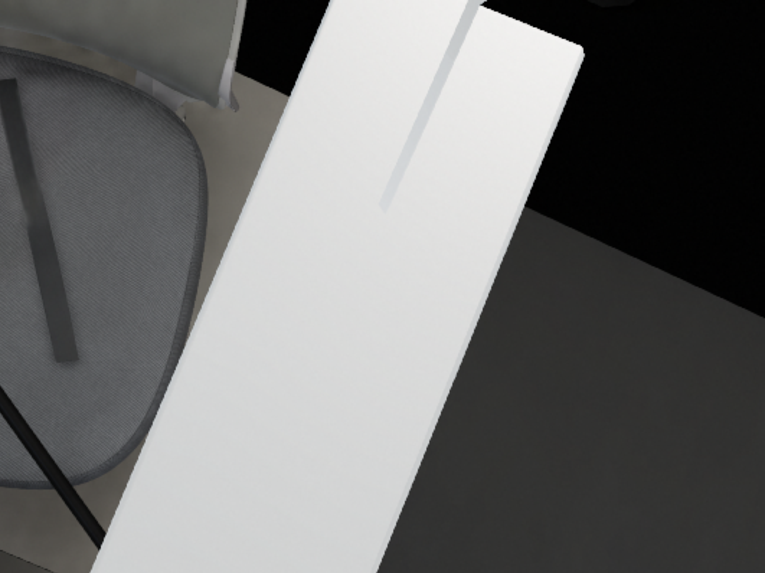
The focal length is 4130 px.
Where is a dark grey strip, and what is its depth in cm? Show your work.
Location: (42, 231)
Endpoints: (4, 79), (68, 361)
Size in pixels = sqrt((68 - 4)^2 + (361 - 79)^2) = 289 px
True size: about 32.9 cm
Depth = focal length * true size / size in pixels = 4130 * 32.9 / 289 = 470.2 cm
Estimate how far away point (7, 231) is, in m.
4.526
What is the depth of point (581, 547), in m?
4.953
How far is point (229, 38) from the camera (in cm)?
430.6
